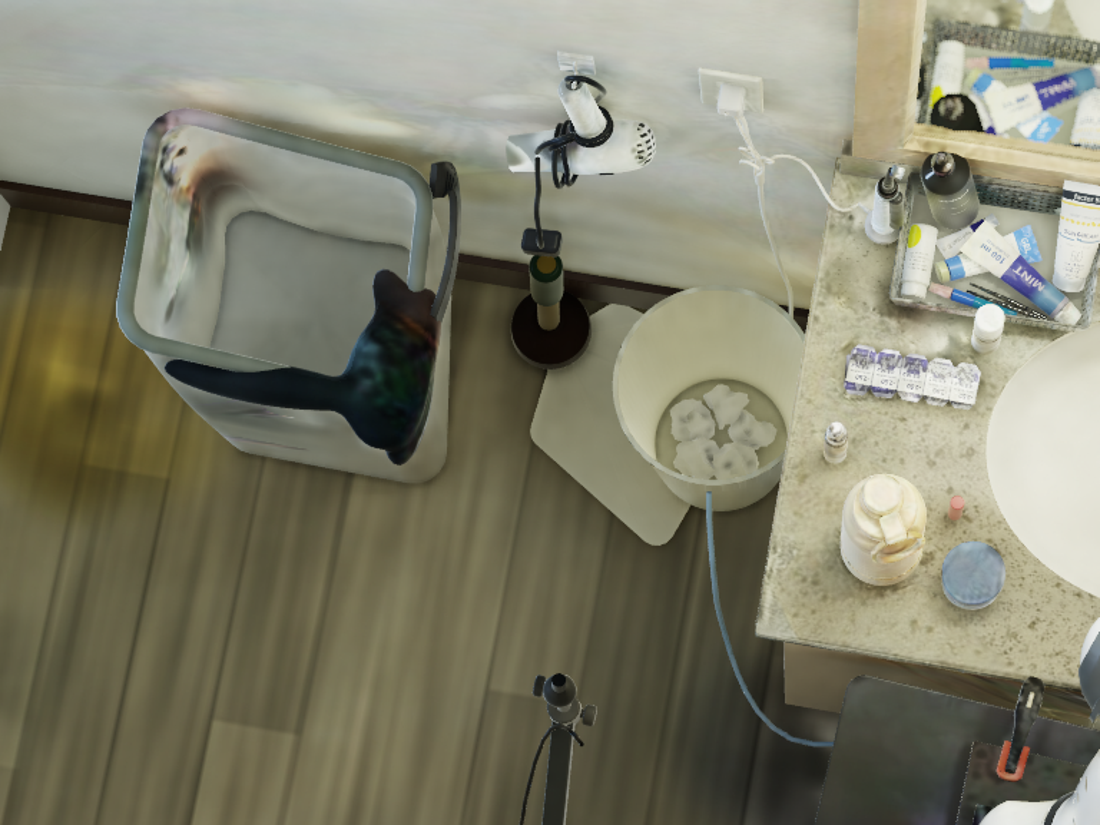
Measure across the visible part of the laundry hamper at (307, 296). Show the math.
Physical size ≈ 40.9 cm
Endpoints: (123, 262), (450, 323)
Size in the image = sqrt((450 - 123)^2 + (323 - 262)^2) = 333 px
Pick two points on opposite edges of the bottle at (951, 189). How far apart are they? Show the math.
Physical size ≈ 5.4 cm
Endpoints: (926, 196), (973, 184)
Size in the image = sqrt((973 - 926)^2 + (196 - 184)^2) = 49 px
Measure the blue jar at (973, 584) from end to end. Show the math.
Physical size ≈ 7.8 cm
Endpoints: (973, 541), (973, 609)
Size in the image = 609 - 541 = 68 px
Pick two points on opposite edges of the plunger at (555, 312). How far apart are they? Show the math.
Physical size ≈ 10.4 cm
Endpoints: (514, 312), (588, 312)
Size in the image = 588 - 514 = 74 px
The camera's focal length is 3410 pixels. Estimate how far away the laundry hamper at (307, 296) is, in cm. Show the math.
Depth = focal length * physical size / size in the image = 3410 * 40.9 / 333 = 418.8 cm
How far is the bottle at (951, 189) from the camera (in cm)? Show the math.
Depth = focal length * physical size / size in the image = 3410 * 5.4 / 49 = 375.8 cm
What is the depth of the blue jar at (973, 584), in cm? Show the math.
Depth = focal length * physical size / size in the image = 3410 * 7.8 / 68 = 391.1 cm
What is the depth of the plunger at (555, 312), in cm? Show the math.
Depth = focal length * physical size / size in the image = 3410 * 10.4 / 74 = 479.2 cm
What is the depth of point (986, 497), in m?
3.86
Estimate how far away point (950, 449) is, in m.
3.88
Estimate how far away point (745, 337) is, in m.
4.59
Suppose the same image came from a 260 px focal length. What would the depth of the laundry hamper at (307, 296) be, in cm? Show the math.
Depth = focal length * physical size / size in the image = 260 * 40.9 / 333 = 31.9 cm
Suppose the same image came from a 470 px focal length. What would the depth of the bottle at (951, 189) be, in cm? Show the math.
Depth = focal length * physical size / size in the image = 470 * 5.4 / 49 = 51.8 cm
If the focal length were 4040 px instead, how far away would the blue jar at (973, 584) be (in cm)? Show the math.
Depth = focal length * physical size / size in the image = 4040 * 7.8 / 68 = 463.4 cm
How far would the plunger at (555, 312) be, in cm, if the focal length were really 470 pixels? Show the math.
Depth = focal length * physical size / size in the image = 470 * 10.4 / 74 = 66.1 cm
